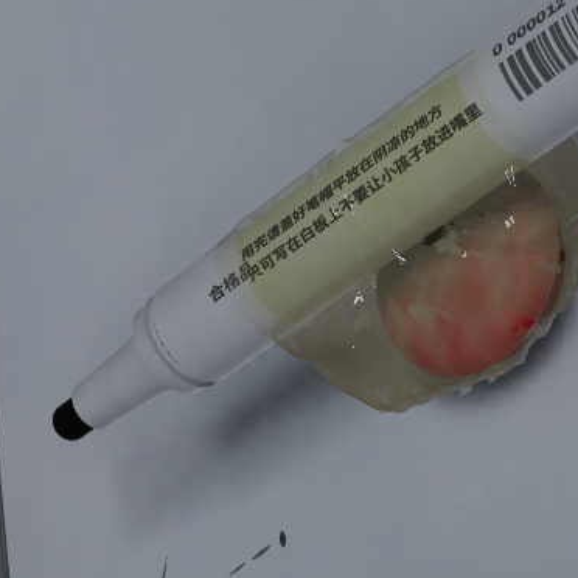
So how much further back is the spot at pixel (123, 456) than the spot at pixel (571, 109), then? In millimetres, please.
81 mm
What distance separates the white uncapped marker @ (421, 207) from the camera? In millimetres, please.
410 mm
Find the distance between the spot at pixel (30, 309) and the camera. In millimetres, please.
513 mm
